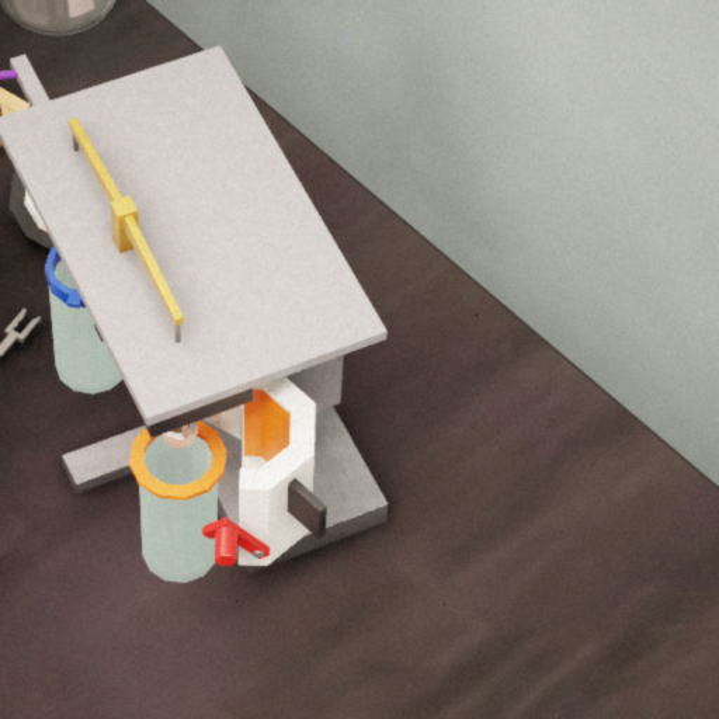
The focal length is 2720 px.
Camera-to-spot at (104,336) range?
1.51 m

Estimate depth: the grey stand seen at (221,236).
1.56 m

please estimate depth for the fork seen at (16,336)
1.76 m

